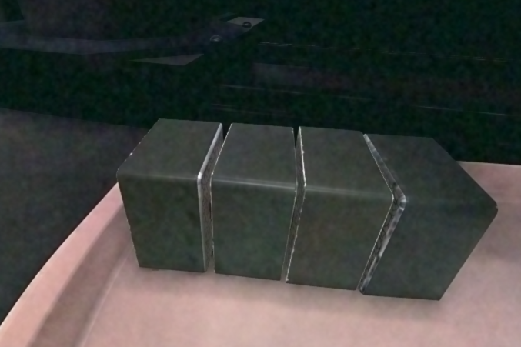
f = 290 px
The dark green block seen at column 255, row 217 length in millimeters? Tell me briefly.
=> That's around 48 mm.
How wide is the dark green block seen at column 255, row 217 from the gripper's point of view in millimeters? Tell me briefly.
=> It's about 21 mm across.
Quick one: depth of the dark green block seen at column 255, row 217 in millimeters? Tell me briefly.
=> Around 74 mm.
